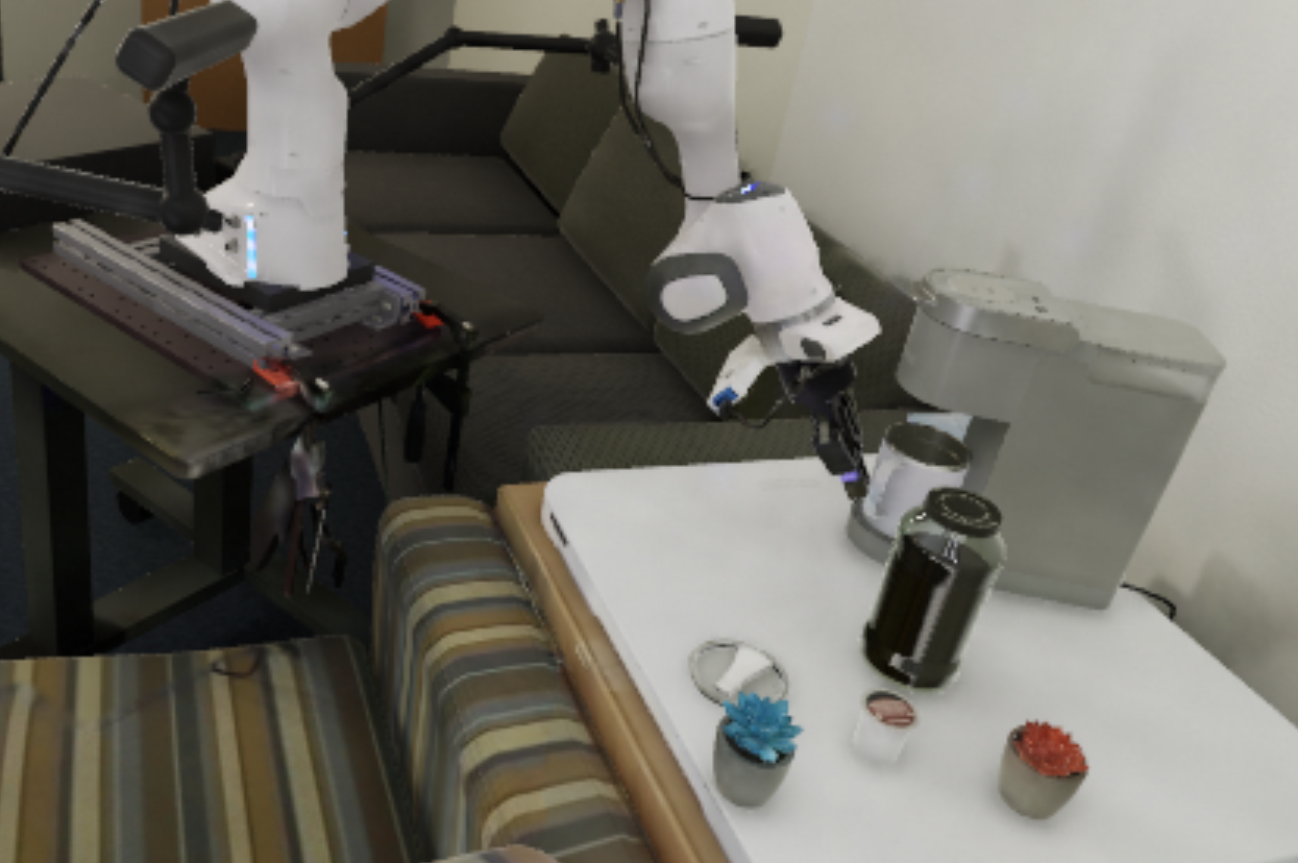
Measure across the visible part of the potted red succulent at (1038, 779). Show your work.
Actual size ≈ 7.5 cm
Opposite edges: (1027, 815), (1056, 727)
Size in the image = √((1056 - 1027)² + (815 - 727)²) = 93 px
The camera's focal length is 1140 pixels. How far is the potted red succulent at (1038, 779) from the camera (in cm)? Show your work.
Distance from the camera = focal length · actual size / size in the image = 1140 · 7.5 / 93 = 91.9 cm
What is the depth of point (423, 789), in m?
1.14
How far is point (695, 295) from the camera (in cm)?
116.6
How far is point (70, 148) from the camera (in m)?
1.61
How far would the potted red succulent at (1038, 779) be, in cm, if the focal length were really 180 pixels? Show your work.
Distance from the camera = focal length · actual size / size in the image = 180 · 7.5 / 93 = 14.5 cm
